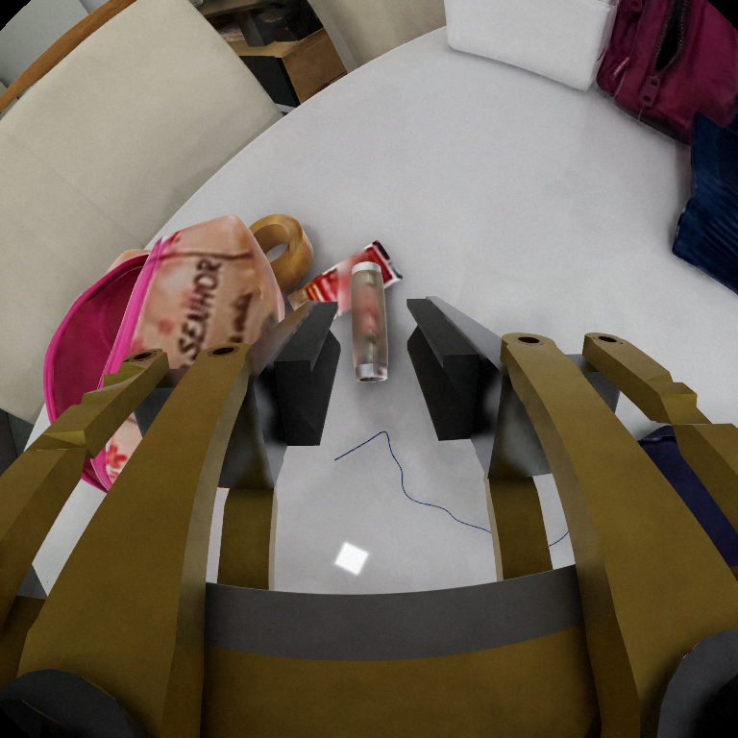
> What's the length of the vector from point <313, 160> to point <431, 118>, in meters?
0.100 meters
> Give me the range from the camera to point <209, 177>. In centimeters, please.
29.7 centimeters, roughly.
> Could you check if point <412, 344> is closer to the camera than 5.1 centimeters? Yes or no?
No.
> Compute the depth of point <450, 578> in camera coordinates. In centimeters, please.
Roughly 13.8 centimeters from the viewpoint.
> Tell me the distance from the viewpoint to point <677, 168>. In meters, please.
Depth: 0.173 meters.
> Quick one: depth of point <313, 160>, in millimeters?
The camera is 224 millimeters from point <313, 160>.
